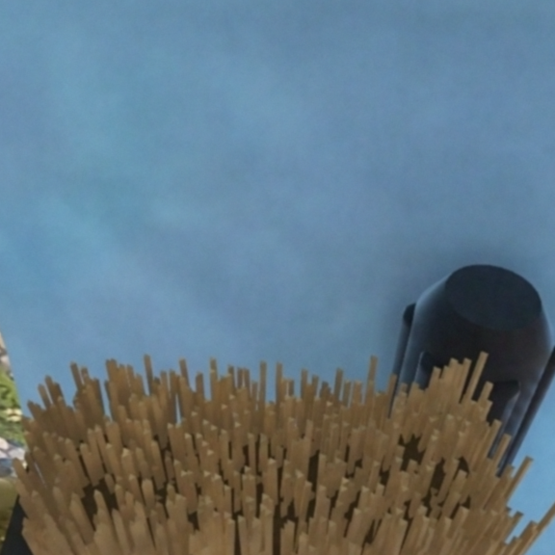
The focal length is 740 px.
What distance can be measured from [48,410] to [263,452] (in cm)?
1.7

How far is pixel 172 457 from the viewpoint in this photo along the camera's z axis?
0.184 feet

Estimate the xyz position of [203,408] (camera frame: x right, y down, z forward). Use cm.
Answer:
(-0.6, 1.0, 5.8)

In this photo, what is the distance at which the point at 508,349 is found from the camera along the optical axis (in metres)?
0.093

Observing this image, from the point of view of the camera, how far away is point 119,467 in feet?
0.174

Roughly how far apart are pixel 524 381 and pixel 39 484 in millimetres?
64

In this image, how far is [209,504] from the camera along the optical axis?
0.047 metres

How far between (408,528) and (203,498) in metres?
0.015

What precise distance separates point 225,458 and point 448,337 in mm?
49

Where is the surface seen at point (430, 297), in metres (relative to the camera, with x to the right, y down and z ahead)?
(0.020, 0.003, 0.099)

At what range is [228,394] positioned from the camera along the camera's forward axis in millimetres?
56

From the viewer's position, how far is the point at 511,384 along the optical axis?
0.094 m

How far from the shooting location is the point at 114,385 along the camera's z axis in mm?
54

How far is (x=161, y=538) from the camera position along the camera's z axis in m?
0.048

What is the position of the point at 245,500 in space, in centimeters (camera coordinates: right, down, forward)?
(-0.2, 1.5, 5.1)

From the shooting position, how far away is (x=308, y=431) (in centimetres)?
5.2

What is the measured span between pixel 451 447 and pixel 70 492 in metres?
0.028

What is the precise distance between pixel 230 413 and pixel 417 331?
0.047 meters
